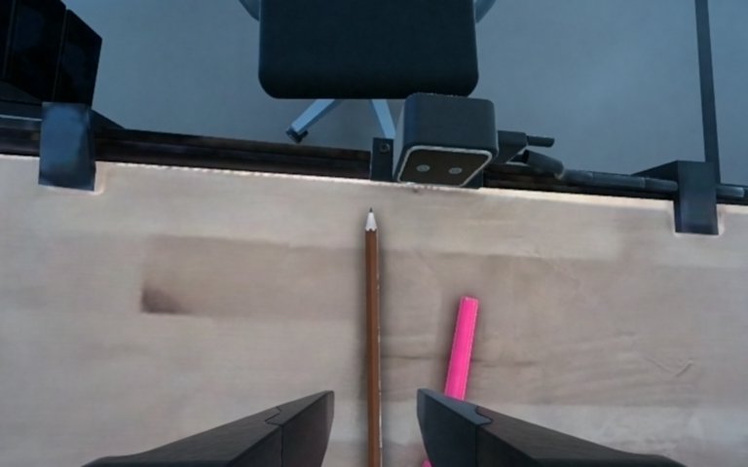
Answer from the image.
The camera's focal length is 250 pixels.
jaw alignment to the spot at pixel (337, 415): Left by 2.3 centimeters; down by 3.8 centimeters.
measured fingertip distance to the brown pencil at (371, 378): 4.2 centimeters.
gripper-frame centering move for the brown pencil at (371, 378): Left by 0.2 centimeters; down by 1.3 centimeters.
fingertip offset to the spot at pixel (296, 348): Left by 4.8 centimeters; up by 0.2 centimeters; forward by 4.6 centimeters.
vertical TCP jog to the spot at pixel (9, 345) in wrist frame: Up by 0.7 centimeters.
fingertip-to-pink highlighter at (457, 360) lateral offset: Right by 4.8 centimeters.
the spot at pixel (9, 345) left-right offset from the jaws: Left by 20.8 centimeters.
